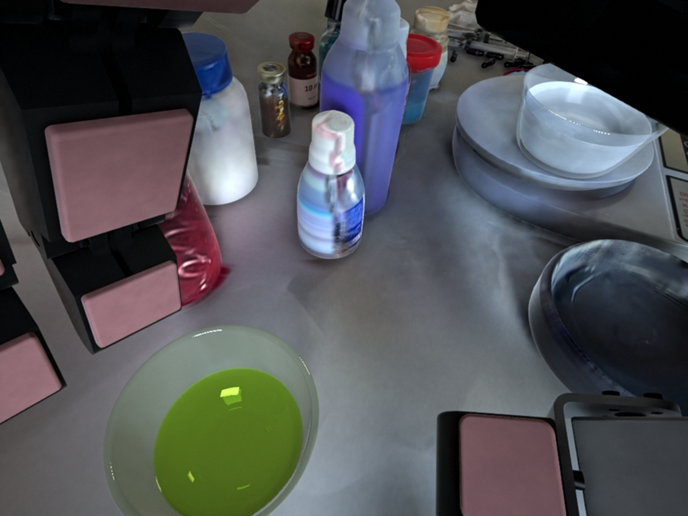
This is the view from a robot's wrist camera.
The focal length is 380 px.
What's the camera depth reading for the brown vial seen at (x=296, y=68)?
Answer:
Looks like 12.1 in.
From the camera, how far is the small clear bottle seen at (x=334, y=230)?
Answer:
I'd estimate 8.3 in.
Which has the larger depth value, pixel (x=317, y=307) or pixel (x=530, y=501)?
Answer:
Pixel (x=317, y=307) is more distant.
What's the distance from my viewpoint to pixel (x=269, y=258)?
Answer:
9.0 in from the camera.
